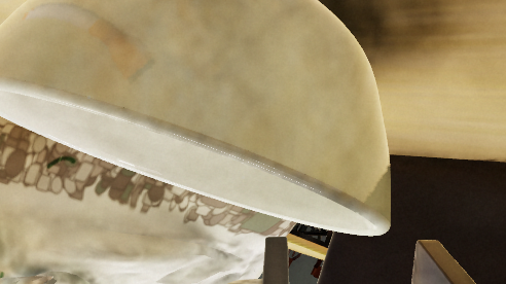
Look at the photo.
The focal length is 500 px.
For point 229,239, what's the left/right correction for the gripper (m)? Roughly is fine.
left 0.05 meters
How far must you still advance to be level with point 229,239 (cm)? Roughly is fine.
18 centimeters
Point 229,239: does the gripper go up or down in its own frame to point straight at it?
down
